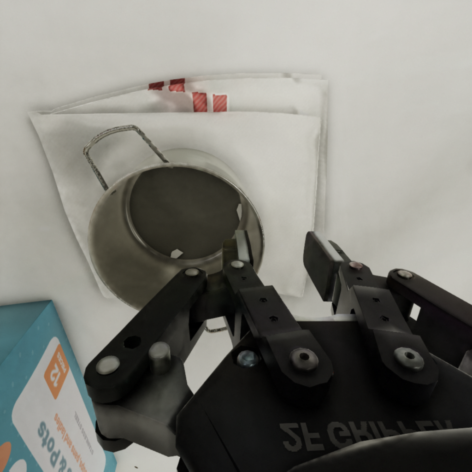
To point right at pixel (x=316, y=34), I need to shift 3.3 cm right and 11.3 cm up.
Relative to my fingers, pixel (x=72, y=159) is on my left.
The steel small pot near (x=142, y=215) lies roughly 10.2 cm from the fingertips.
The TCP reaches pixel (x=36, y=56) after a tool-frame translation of 14.1 cm left, 9.9 cm up and 6.7 cm forward.
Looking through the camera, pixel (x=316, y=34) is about 19.2 cm away.
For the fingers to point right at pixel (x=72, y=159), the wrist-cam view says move up.
